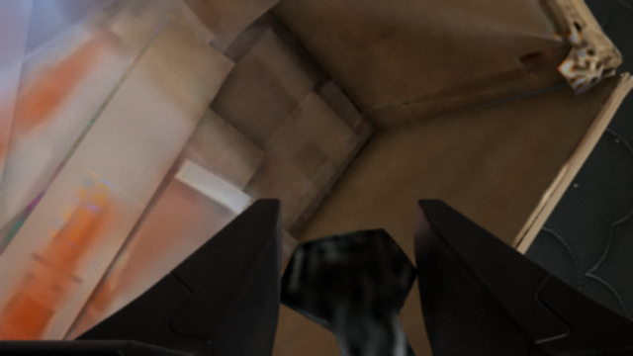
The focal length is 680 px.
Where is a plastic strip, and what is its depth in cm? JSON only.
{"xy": [34, 309], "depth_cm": 33.0}
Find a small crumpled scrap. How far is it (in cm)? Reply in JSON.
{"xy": [316, 287], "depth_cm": 12.1}
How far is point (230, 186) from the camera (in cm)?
38.6
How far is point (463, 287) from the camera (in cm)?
9.2
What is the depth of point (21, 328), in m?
0.326
